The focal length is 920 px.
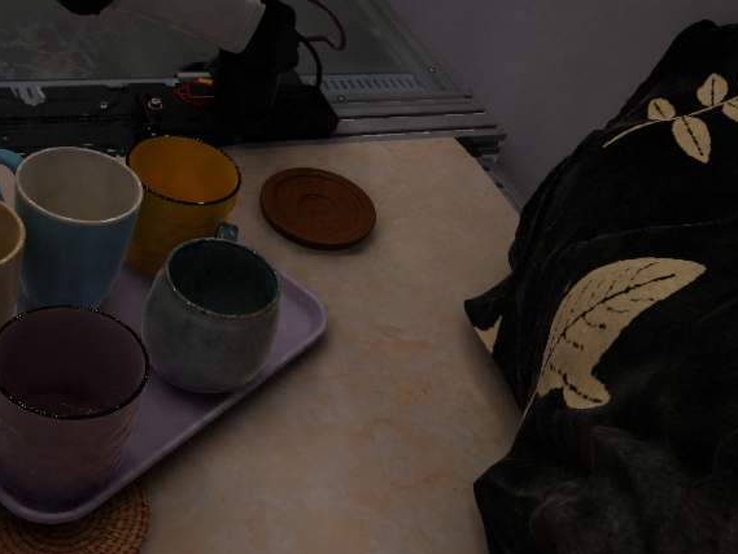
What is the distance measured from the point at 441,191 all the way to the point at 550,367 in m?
0.377

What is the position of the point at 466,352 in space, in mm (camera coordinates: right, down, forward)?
(82, 64, 783)

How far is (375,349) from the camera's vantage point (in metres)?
0.758

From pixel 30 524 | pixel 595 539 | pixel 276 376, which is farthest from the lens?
pixel 276 376

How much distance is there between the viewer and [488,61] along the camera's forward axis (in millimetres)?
1081

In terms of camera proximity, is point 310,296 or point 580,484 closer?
point 580,484

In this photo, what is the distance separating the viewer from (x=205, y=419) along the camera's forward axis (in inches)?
24.83

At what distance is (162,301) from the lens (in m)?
0.617

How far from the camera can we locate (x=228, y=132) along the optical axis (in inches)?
35.63

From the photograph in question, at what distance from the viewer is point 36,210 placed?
0.601 metres

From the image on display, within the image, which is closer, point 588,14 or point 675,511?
point 675,511

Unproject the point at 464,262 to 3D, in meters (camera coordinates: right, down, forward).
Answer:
(0.090, -0.013, 0.870)

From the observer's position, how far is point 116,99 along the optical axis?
35.93 inches

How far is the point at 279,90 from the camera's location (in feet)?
3.189

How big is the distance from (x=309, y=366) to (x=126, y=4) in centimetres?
30.0

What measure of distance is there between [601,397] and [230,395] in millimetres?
272

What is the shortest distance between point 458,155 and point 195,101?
28.6cm
